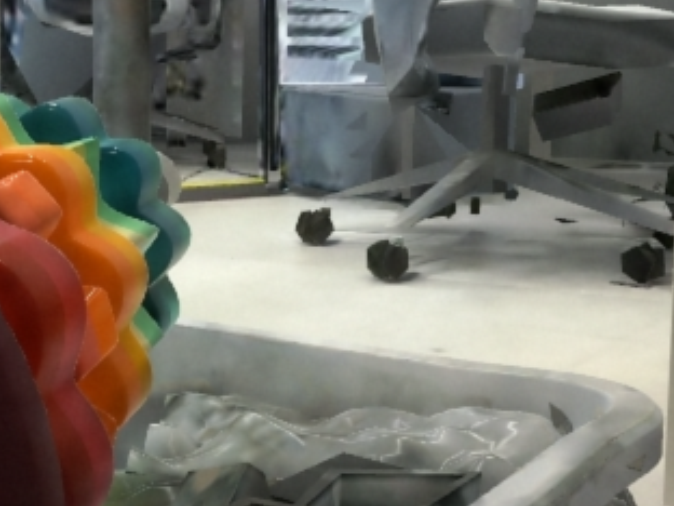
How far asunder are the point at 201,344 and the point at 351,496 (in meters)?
0.186

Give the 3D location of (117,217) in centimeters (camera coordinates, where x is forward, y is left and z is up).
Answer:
(41.2, 6.1, 1.0)

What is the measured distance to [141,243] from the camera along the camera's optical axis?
0.399 meters

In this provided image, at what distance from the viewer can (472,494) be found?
15.22 inches

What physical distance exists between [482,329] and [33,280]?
1.736 m

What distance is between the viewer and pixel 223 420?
0.529m

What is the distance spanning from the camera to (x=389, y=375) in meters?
0.527

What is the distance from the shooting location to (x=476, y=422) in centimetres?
48.9

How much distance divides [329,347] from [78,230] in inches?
7.64

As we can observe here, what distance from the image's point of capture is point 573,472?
396 millimetres

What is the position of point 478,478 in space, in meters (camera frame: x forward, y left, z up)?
(0.390, -0.036, -0.058)

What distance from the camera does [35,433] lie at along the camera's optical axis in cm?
23.9

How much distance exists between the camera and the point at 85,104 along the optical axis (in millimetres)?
456

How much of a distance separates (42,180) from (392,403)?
8.34 inches

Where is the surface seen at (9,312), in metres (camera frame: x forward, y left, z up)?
(0.268, 0.060, -0.011)

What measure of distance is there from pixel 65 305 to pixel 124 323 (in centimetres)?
8.4

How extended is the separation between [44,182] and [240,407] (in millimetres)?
204

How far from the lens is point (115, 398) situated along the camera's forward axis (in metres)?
0.353
